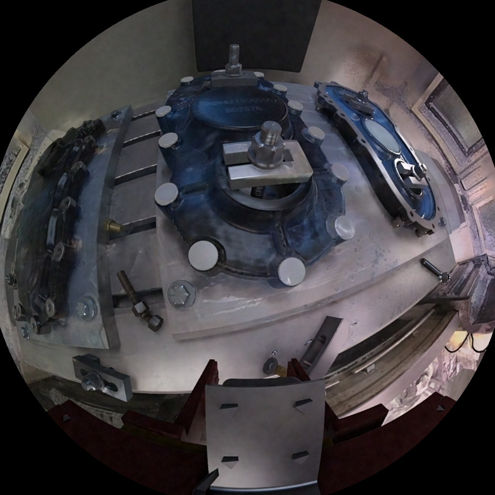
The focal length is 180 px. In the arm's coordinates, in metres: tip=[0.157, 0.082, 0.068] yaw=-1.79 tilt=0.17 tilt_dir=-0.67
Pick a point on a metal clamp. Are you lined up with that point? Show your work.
Metal clamp: at (317, 359)
Where the gripper would land: (245, 343)
Gap right in the picture ~ 0.077 m
Gap up in the picture ~ -0.017 m
Picture right, in the arm's axes = (cos(yaw), sin(yaw)) = (cos(-1.79), sin(-1.79)) = (-0.217, -0.976)
Picture up, in the arm's axes = (-sin(yaw), cos(yaw)) = (0.976, -0.217)
Move = gap right * picture right + gap up * picture up = 0.077 * (-0.217, -0.976) + (-0.017) * (0.976, -0.217) = (-0.033, -0.071) m
New position = tip + move = (0.157, 0.082) + (-0.033, -0.071) = (0.124, 0.011) m
Distance to move = sqrt((-0.033)**2 + (-0.071)**2) = 0.078 m
Lined up (within 0.02 m)? 0.078 >= 0.02, so no
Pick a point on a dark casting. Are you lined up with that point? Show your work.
Dark casting: at (51, 205)
Where the gripper would land: (245, 343)
Gap right in the picture ~ -0.294 m
Gap up in the picture ~ 0.160 m
Picture right, in the arm's axes = (cos(yaw), sin(yaw)) = (cos(-1.79), sin(-1.79)) = (-0.217, -0.976)
Picture up, in the arm's axes = (-sin(yaw), cos(yaw)) = (0.976, -0.217)
Move = gap right * picture right + gap up * picture up = -0.294 * (-0.217, -0.976) + 0.160 * (0.976, -0.217) = (0.220, 0.252) m
New position = tip + move = (0.157, 0.082) + (0.220, 0.252) = (0.377, 0.334) m
Distance to move = sqrt(0.220**2 + 0.252**2) = 0.335 m
Lined up (within 0.02 m)? 0.335 >= 0.02, so no
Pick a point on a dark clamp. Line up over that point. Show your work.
Dark clamp: at (91, 365)
Where the gripper would land: (245, 343)
Gap right in the picture ~ -0.204 m
Gap up in the picture ~ -0.052 m
Picture right, in the arm's axes = (cos(yaw), sin(yaw)) = (cos(-1.79), sin(-1.79)) = (-0.217, -0.976)
Picture up, in the arm's axes = (-sin(yaw), cos(yaw)) = (0.976, -0.217)
Move = gap right * picture right + gap up * picture up = -0.204 * (-0.217, -0.976) + (-0.052) * (0.976, -0.217) = (-0.006, 0.210) m
New position = tip + move = (0.157, 0.082) + (-0.006, 0.210) = (0.151, 0.292) m
Distance to move = sqrt((-0.006)**2 + 0.210**2) = 0.210 m
Lined up before the move (within 0.02 m)? 0.210 >= 0.02, so no
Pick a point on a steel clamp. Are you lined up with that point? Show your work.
Steel clamp: at (244, 178)
Where the gripper would land: (245, 343)
Gap right in the picture ~ -0.008 m
Gap up in the picture ~ 0.149 m
Picture right, in the arm's axes = (cos(yaw), sin(yaw)) = (cos(-1.79), sin(-1.79)) = (-0.217, -0.976)
Picture up, in the arm's axes = (-sin(yaw), cos(yaw)) = (0.976, -0.217)
Move = gap right * picture right + gap up * picture up = -0.008 * (-0.217, -0.976) + 0.149 * (0.976, -0.217) = (0.147, -0.025) m
New position = tip + move = (0.157, 0.082) + (0.147, -0.025) = (0.304, 0.057) m
Distance to move = sqrt(0.147**2 + (-0.025)**2) = 0.149 m
Lined up (within 0.02 m)? 0.149 >= 0.02, so no
